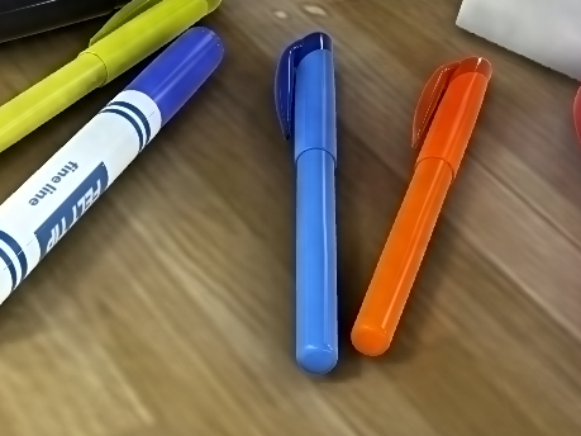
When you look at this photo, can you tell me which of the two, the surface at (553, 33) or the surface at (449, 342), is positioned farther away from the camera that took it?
surface at (553, 33)
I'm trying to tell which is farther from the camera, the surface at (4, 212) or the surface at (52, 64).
surface at (52, 64)
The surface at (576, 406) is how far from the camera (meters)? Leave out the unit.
0.306
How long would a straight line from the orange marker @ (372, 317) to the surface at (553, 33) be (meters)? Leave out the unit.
0.163
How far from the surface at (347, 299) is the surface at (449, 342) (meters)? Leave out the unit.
0.025
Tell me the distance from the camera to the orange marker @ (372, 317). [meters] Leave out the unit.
0.297
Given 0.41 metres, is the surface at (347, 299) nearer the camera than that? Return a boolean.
true
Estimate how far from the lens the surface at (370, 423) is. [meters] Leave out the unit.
0.285
